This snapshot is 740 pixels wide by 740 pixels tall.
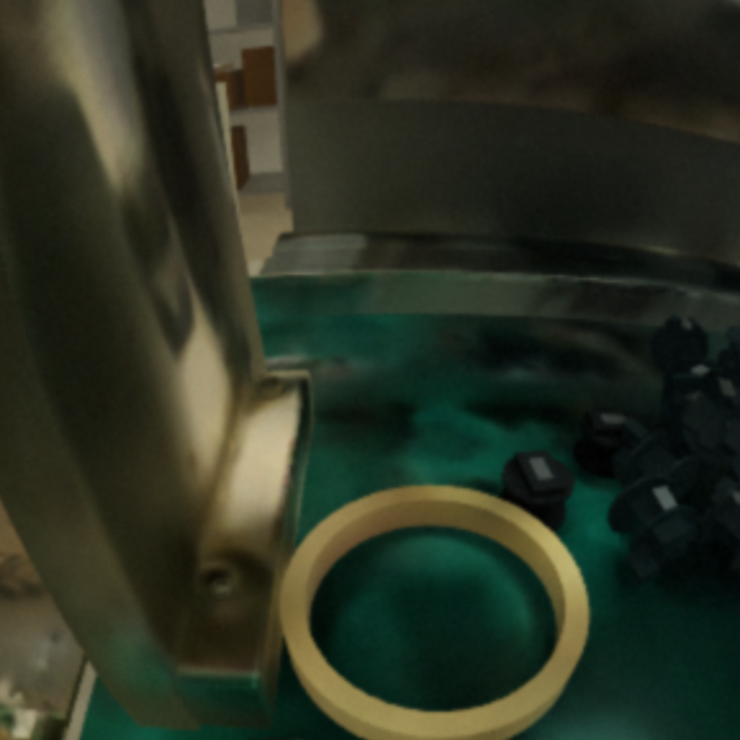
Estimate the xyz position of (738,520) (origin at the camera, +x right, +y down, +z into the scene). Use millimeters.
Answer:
(143, 51, 195)

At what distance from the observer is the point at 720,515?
0.654ft

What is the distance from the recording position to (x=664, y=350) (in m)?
0.318

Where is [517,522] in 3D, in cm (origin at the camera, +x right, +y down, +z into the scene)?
(5.4, 5.4, 20.6)

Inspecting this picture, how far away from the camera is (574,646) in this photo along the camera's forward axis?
160mm

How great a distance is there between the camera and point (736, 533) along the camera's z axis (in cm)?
19.2

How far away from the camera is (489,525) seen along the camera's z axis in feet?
0.705

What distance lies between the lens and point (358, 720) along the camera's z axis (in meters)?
0.144

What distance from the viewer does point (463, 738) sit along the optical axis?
0.139 m

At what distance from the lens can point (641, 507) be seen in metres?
0.202

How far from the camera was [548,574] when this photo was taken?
0.634 ft
